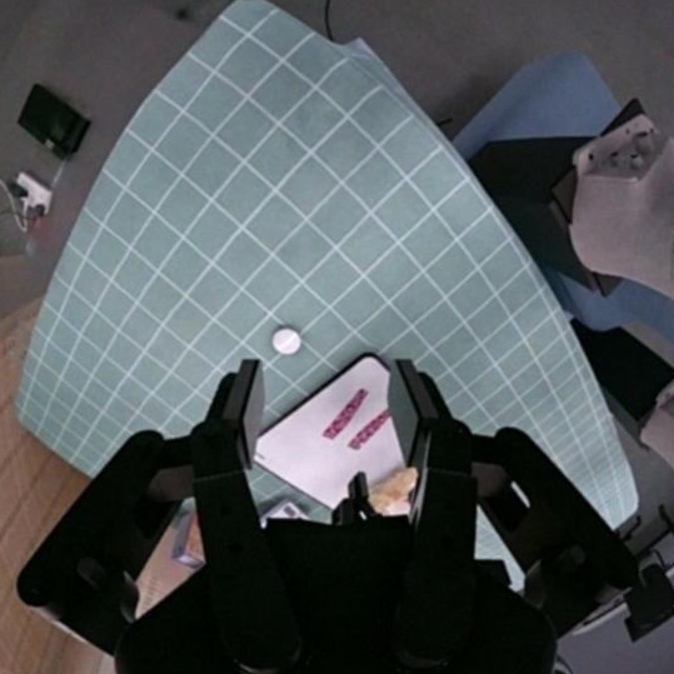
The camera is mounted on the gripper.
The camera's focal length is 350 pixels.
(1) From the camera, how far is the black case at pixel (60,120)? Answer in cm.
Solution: Looks like 72.6 centimetres.
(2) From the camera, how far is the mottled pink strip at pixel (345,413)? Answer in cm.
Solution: Looks like 40.8 centimetres.
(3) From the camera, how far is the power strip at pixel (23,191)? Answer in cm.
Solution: Looks like 80.8 centimetres.
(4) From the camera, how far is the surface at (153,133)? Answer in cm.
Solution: Looks like 25.9 centimetres.
